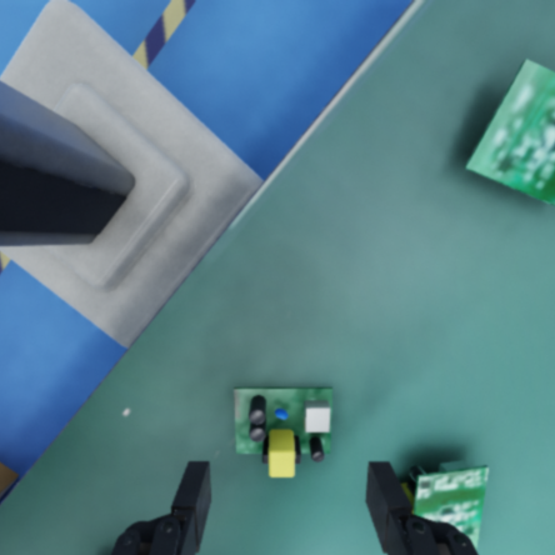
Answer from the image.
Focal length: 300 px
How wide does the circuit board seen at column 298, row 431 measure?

1.9 inches

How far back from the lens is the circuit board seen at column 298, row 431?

5.8 inches

